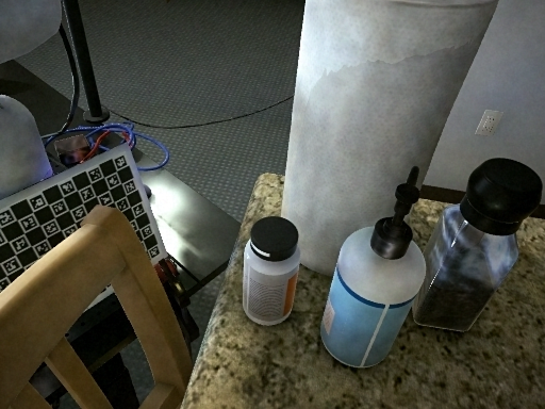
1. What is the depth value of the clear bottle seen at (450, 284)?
38.3 centimeters
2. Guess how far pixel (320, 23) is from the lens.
31.7 centimeters
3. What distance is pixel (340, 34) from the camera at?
30.7 centimeters
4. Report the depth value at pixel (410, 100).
32.2 centimeters
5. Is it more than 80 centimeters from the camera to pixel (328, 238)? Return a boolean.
False
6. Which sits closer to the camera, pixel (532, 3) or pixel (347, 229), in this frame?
Pixel (347, 229)
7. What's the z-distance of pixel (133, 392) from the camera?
90.2 centimeters
